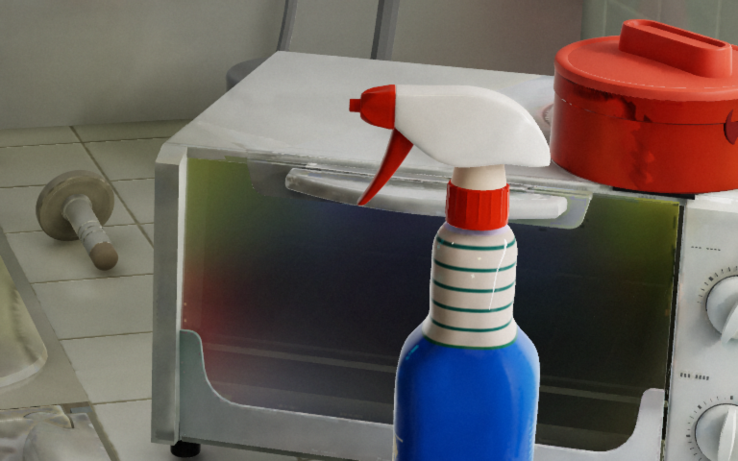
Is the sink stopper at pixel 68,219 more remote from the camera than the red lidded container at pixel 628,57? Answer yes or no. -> Yes
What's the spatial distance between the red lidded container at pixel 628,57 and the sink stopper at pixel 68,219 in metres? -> Best guess: 0.57m.
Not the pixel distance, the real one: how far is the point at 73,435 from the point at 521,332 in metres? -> Straight line: 0.34m.
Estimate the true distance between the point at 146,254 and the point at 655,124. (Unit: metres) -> Somewhere around 0.58m.
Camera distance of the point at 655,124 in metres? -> About 1.17m from the camera.
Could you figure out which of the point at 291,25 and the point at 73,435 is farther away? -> The point at 291,25 is the more distant one.
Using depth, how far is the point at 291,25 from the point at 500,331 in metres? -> 0.66m
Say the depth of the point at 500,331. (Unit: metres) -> It's about 1.10m away.
